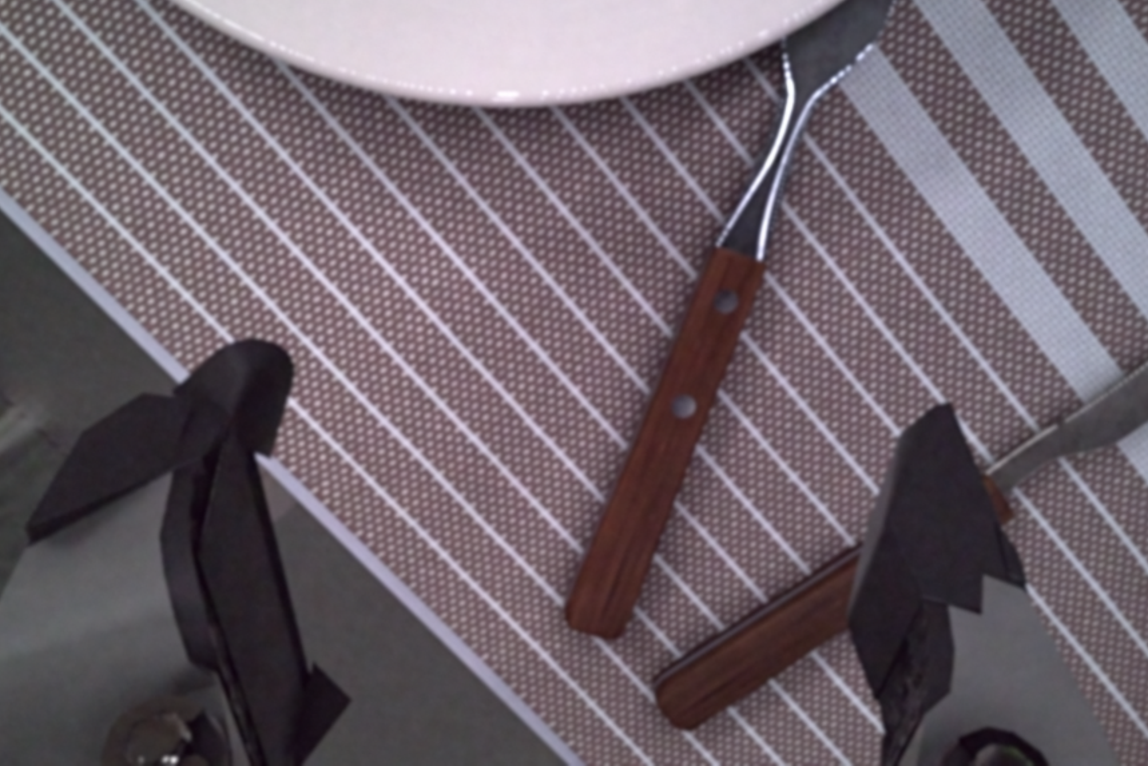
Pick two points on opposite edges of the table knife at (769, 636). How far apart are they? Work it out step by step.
Real size ≈ 1.6 cm
Edges: (752, 610), (788, 666)
Apparent size = √((788 − 752)² + (666 − 610)²) = 67 px
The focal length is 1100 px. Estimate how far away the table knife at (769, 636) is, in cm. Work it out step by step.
Distance from the camera = focal length × real size ÷ apparent size = 1100 × 1.6 ÷ 67 = 26.3 cm
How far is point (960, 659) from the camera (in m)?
0.111
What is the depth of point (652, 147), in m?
0.243
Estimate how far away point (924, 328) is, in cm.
25.6
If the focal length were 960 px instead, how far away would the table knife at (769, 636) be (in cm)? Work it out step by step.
Distance from the camera = focal length × real size ÷ apparent size = 960 × 1.6 ÷ 67 = 22.9 cm
